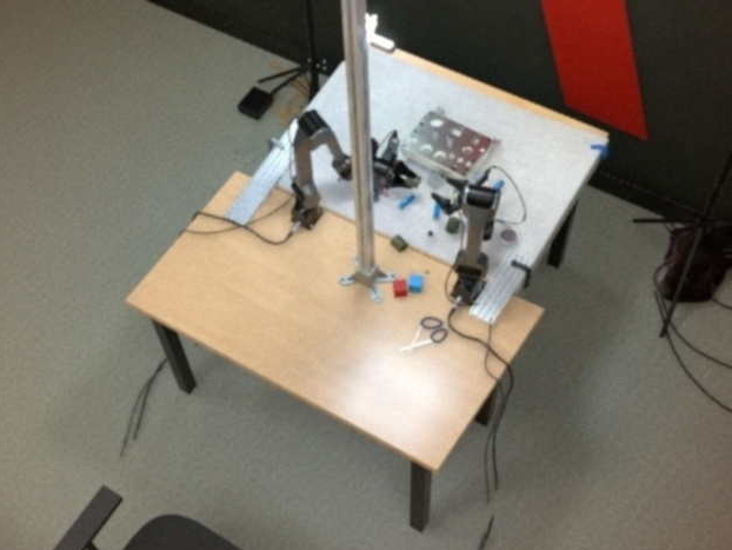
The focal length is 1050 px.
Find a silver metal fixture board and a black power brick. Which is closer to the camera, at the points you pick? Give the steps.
Silver metal fixture board: at (426, 140), depth ≈ 347.3 cm
Black power brick: at (257, 105), depth ≈ 461.8 cm
Compare the depths: 347.3 < 461.8
Closer: silver metal fixture board
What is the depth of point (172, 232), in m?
4.37
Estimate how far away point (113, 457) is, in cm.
386.8
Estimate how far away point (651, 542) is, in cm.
351.9
